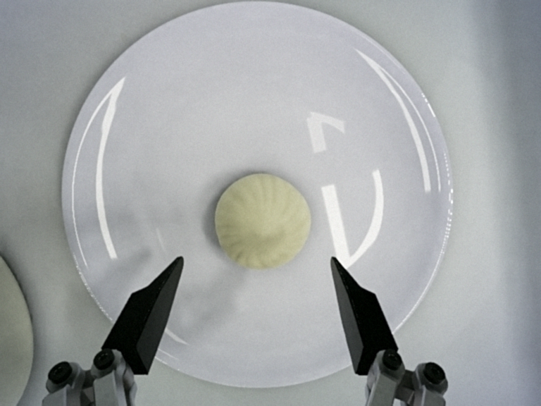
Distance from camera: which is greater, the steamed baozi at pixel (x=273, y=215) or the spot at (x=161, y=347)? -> spot at (x=161, y=347)
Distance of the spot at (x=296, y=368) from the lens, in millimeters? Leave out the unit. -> 240
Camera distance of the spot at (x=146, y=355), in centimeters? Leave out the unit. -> 11.1
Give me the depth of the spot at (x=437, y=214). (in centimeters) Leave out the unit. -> 21.8
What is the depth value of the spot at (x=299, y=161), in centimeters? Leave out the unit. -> 22.7
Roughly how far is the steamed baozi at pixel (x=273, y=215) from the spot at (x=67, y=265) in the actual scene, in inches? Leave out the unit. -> 8.1
